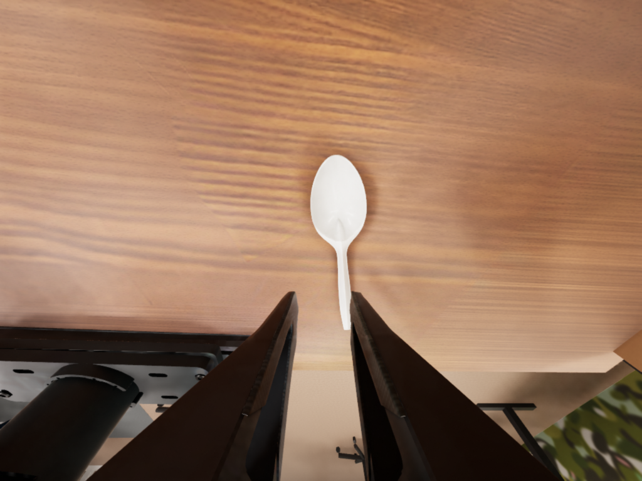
Query: Give me the depth of the white spoon at (342, 227).
Result: 13.6 cm
Query: Compute the depth of the spot at pixel (355, 297) in camera coordinates.
Result: 8.7 cm
Query: From where the camera sits, does the spot at pixel (219, 289) lie nearer than the spot at pixel (511, 71)? (yes/no)
Result: no
